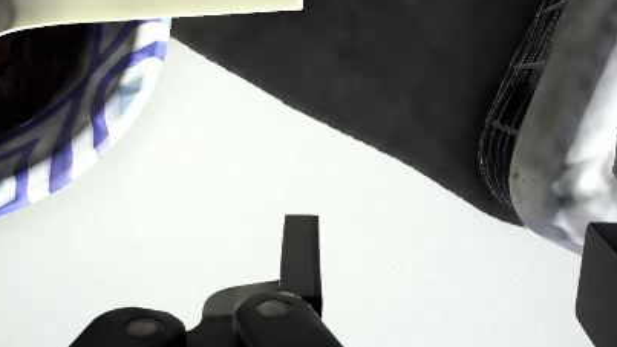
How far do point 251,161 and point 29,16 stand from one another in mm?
94

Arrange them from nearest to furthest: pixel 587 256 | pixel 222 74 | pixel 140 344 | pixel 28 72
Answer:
pixel 140 344 → pixel 587 256 → pixel 28 72 → pixel 222 74

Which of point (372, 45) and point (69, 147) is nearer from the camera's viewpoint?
point (69, 147)

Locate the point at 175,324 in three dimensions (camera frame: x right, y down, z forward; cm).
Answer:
(-1.9, 2.1, 11.4)

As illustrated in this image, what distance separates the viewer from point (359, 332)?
0.31 m

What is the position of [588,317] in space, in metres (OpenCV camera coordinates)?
(0.054, 0.028, 0.161)

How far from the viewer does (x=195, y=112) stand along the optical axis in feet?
0.97

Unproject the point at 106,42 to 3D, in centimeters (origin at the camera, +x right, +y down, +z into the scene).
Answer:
(-6.7, -4.4, 26.9)

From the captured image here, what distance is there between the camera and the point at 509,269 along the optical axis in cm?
32.8

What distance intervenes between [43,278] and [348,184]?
0.12 metres

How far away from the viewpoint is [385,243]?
1.034 feet

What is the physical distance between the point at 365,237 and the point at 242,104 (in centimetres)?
6.9

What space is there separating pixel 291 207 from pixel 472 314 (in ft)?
0.28

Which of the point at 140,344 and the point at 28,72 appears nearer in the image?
the point at 140,344

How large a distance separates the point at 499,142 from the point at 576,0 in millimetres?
58

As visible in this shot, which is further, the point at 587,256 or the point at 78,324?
the point at 78,324

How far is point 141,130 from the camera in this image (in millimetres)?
292

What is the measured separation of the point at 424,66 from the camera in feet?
1.05

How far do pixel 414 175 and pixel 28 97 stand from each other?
0.14m

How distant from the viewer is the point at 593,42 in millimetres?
245

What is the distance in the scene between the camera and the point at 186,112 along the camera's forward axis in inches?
11.66

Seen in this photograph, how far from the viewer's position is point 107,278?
290mm

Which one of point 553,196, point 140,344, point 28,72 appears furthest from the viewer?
point 28,72
